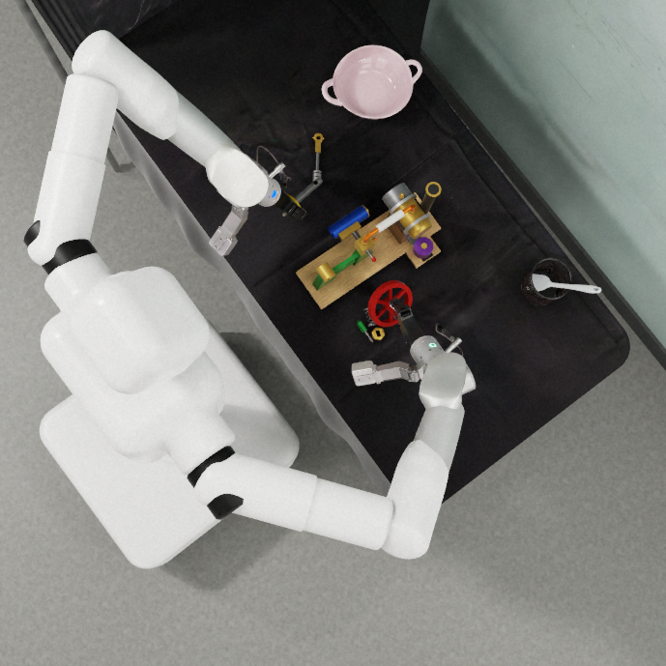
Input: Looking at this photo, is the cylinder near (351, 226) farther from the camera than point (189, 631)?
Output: No.
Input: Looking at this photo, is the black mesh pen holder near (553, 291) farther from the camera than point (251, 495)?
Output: Yes.
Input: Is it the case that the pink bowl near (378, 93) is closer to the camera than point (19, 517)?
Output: Yes.
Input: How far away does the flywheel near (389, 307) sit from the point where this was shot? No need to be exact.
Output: ~2.0 metres.
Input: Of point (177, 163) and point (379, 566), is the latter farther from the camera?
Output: Yes.
